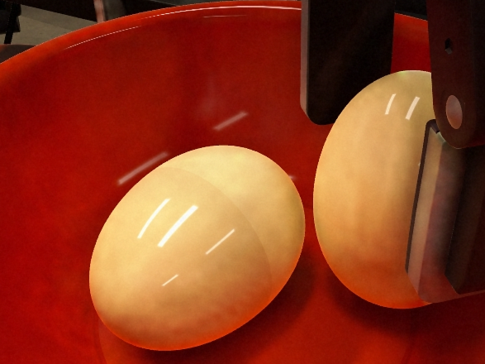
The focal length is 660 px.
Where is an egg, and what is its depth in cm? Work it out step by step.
Location: (206, 258)
Endpoints: (113, 333), (279, 166)
Size in pixels = sqrt((279 - 113)**2 + (333 - 166)**2) = 235 px
True size ~ 5.6 cm
Distance from the camera = focal length * true size / size in pixels = 660 * 5.6 / 235 = 15.7 cm
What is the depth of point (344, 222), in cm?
15.1
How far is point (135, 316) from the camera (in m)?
0.143
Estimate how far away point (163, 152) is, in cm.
21.8
